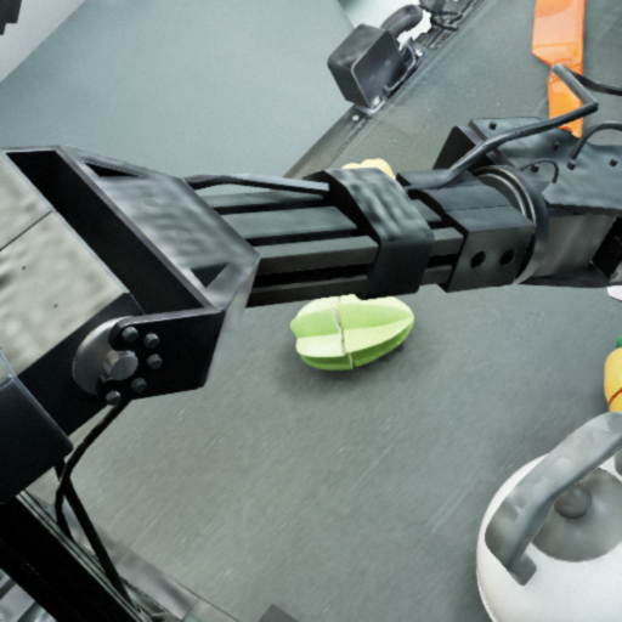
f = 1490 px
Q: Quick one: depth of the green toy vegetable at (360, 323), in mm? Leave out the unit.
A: 947
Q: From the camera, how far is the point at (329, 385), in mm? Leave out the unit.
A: 967
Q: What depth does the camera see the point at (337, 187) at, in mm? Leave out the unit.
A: 521
